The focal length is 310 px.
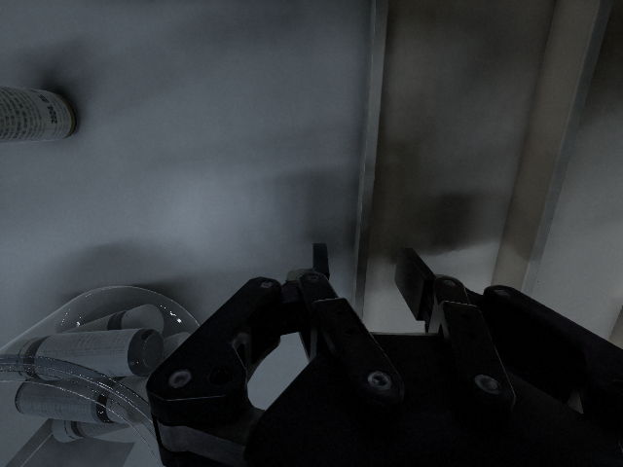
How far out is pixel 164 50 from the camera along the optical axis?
15.1 centimetres

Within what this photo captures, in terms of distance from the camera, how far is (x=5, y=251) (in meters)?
0.188

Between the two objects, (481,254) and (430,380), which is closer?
(430,380)

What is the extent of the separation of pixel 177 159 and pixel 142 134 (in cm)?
2.1

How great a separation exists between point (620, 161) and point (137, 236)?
10.85 inches

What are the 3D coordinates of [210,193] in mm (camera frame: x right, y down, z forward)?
(-57, -23, 175)

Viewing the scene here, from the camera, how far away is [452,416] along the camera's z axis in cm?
7.1

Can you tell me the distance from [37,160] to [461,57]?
9.02 inches

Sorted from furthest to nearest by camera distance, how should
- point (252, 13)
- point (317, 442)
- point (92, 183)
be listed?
point (92, 183) → point (252, 13) → point (317, 442)

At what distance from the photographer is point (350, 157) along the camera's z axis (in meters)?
0.169

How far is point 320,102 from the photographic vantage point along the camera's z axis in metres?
0.159

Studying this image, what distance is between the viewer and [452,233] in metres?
0.182

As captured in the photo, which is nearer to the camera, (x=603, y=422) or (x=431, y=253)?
(x=603, y=422)

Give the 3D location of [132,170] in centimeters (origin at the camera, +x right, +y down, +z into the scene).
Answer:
(-9.9, -3.5, 17.1)

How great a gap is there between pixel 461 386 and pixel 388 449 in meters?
0.023

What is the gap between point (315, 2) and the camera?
0.145 metres

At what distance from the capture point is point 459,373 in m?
0.076
